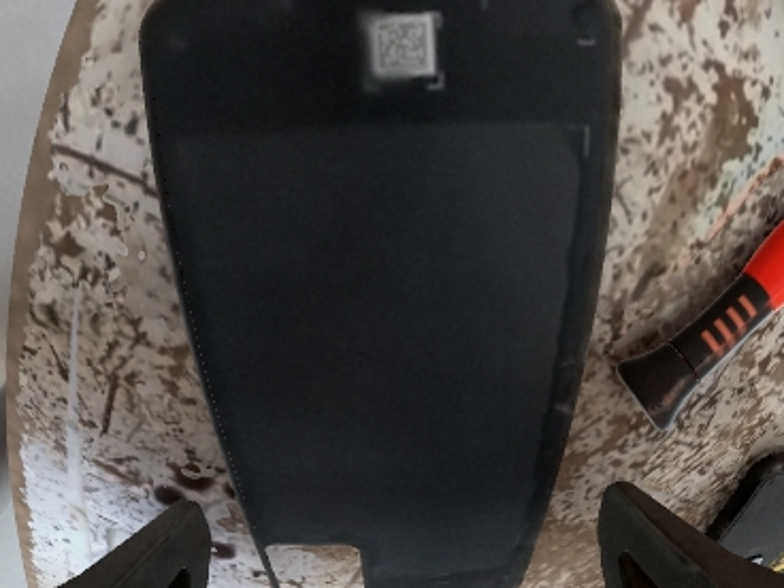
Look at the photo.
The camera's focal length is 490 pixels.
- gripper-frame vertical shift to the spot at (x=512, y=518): 1.1 cm down
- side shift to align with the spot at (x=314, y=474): 1.9 cm left
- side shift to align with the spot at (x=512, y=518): 2.7 cm right
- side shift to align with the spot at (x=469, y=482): 1.4 cm right
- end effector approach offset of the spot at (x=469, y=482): 0.7 cm
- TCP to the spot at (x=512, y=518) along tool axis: 0.8 cm
